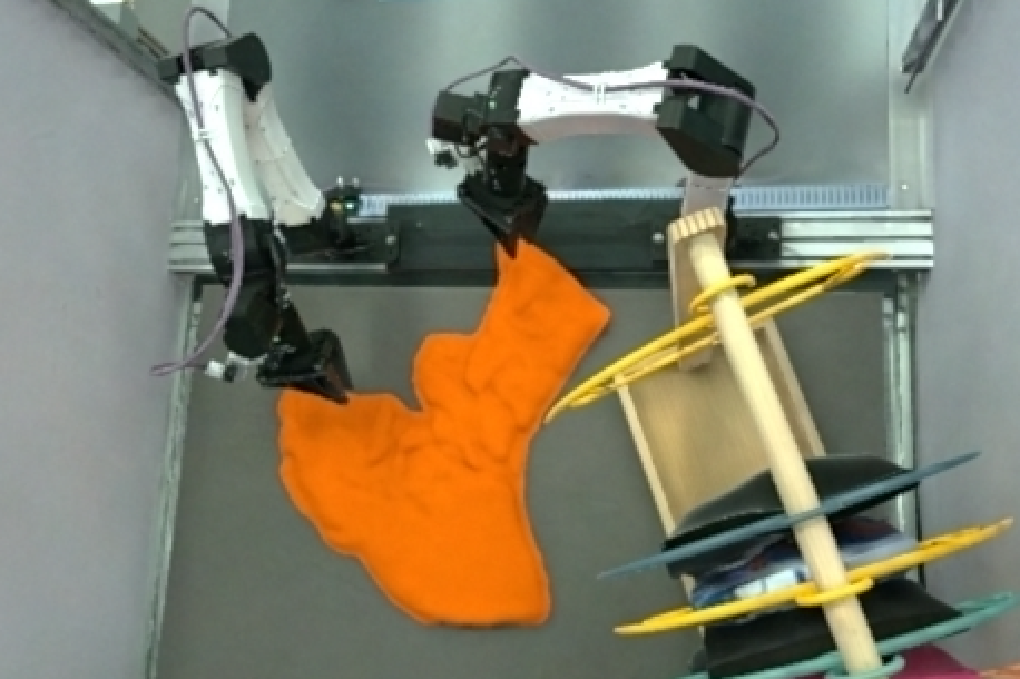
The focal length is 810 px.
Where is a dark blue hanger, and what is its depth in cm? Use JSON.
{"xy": [842, 499], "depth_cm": 70.4}
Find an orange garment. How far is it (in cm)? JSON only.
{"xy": [499, 386], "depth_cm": 125.9}
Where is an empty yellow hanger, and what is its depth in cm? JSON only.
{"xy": [582, 390], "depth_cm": 79.4}
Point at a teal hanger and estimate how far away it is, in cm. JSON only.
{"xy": [776, 675], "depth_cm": 69.6}
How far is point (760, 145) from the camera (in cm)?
126.9
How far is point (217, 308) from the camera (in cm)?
139.1
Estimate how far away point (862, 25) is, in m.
1.27
